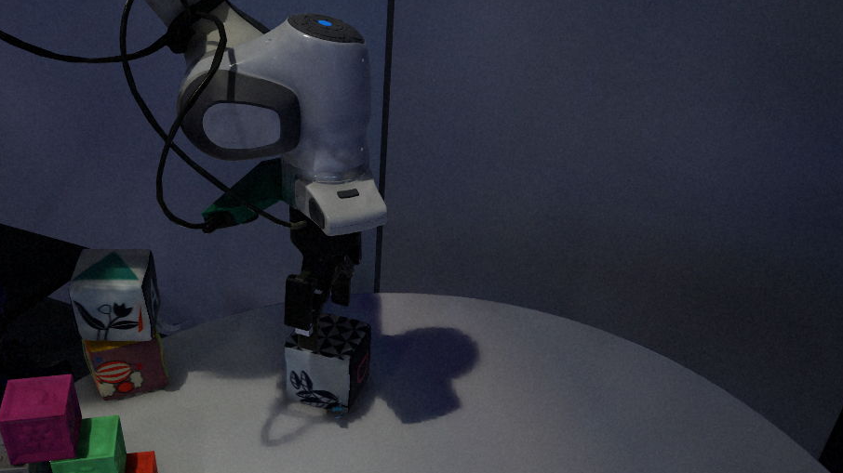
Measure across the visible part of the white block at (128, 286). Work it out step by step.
Physical span ≈ 10.4 cm
Edge pixels: (128, 249), (128, 341)
Span in pixels = 341 - 249 = 92 px
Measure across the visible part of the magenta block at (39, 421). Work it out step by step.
Physical span ≈ 7.6 cm
Edge pixels: (34, 377), (44, 461)
Span in pixels = sqrt((44 - 34)^2 + (461 - 377)^2) = 85 px
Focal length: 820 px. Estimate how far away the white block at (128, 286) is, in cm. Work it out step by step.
Depth = focal length * physical span / span in pixels = 820 * 10.4 / 92 = 92.7 cm
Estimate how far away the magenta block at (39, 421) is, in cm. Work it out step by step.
Depth = focal length * physical span / span in pixels = 820 * 7.6 / 85 = 73.3 cm
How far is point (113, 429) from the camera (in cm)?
76.8
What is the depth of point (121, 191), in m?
2.00
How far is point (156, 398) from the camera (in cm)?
96.0
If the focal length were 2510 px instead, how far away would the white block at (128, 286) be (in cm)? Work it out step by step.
Depth = focal length * physical span / span in pixels = 2510 * 10.4 / 92 = 283.7 cm
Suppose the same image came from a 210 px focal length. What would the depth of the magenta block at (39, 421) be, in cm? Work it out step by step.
Depth = focal length * physical span / span in pixels = 210 * 7.6 / 85 = 18.8 cm
